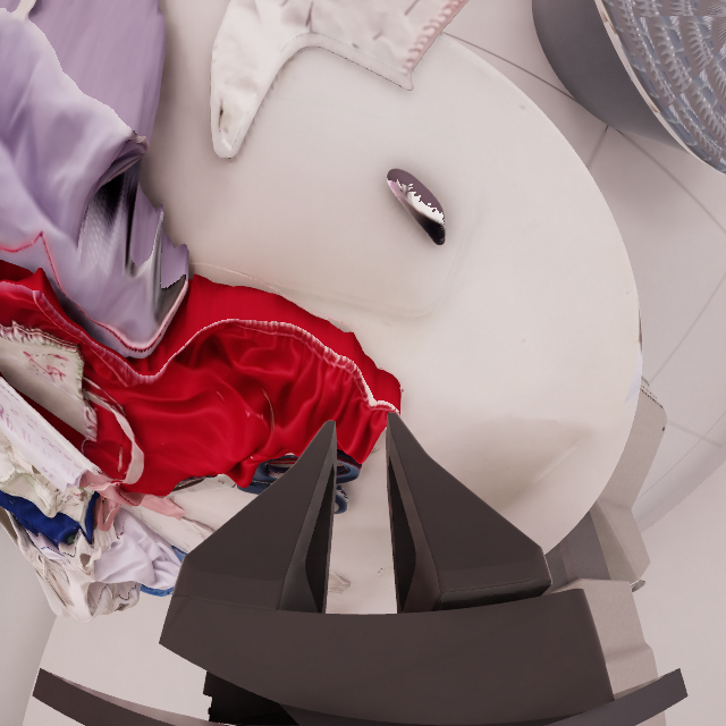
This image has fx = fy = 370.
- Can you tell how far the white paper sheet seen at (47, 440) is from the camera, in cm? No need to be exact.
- around 21cm
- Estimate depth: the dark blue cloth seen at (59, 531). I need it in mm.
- around 301mm
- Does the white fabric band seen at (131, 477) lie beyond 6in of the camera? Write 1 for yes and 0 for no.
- 1
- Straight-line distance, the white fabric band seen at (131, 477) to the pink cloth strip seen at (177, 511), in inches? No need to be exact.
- around 6in
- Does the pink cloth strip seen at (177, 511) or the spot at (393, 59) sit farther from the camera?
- the pink cloth strip seen at (177, 511)
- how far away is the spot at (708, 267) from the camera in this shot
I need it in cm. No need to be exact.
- around 74cm
